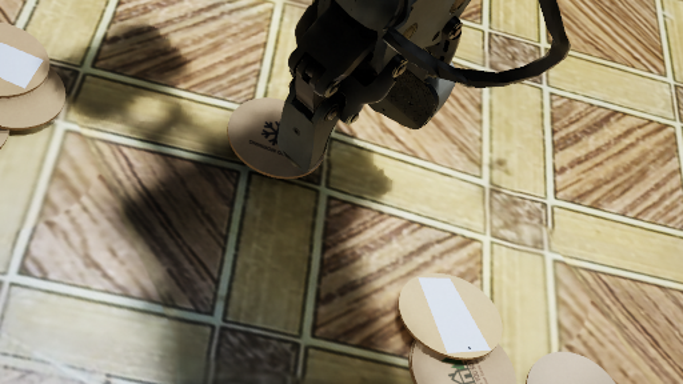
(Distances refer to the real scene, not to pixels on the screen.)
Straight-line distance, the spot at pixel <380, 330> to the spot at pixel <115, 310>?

approximately 5.0 inches

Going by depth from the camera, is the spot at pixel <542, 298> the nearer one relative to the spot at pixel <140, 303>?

no

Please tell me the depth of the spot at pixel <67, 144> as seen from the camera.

approximately 20.5 inches

